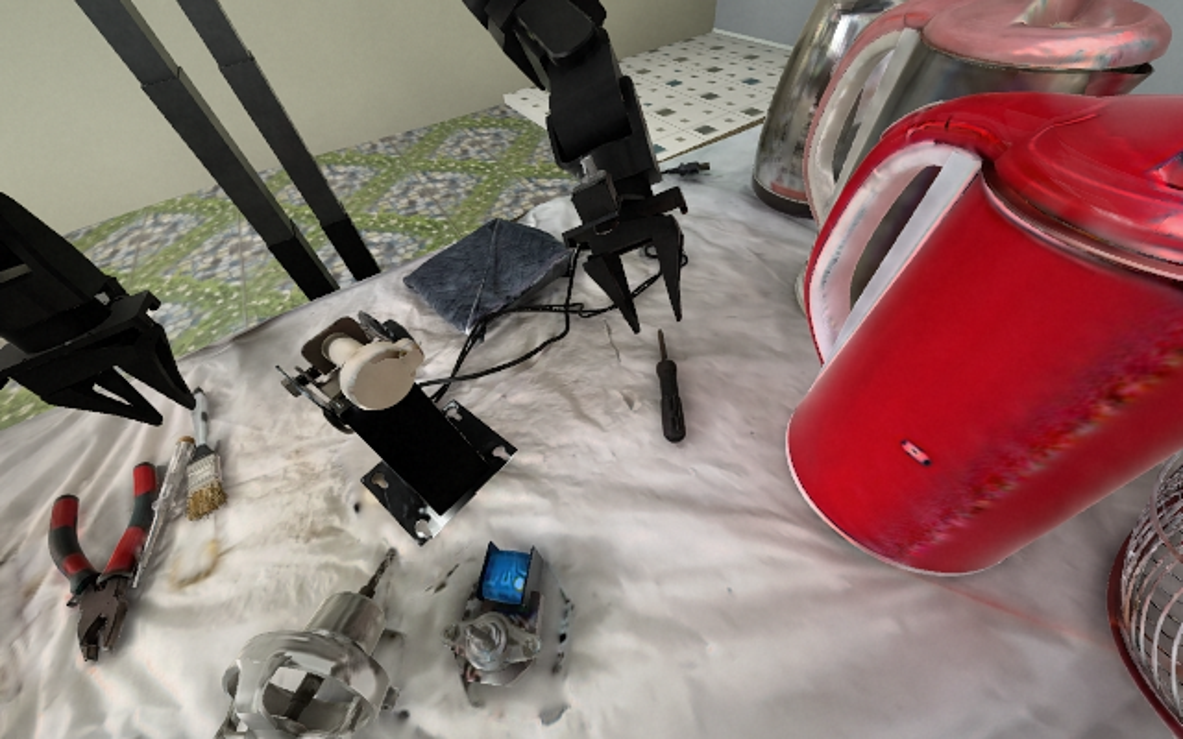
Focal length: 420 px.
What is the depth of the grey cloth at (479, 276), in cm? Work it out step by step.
Actual size ≈ 17.0 cm
Edges: (430, 306), (552, 234)
Apparent size = √((552 - 430)² + (306 - 234)²) = 142 px
Distance from the camera = focal length · actual size / apparent size = 420 · 17.0 / 142 = 50.3 cm
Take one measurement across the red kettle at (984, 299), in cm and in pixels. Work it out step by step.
Actual size ≈ 26.5 cm
Edges: (984, 92), (984, 568)
Apparent size = 568 - 92 = 476 px
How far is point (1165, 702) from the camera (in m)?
0.20
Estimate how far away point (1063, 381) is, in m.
0.17
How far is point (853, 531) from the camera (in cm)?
29.5
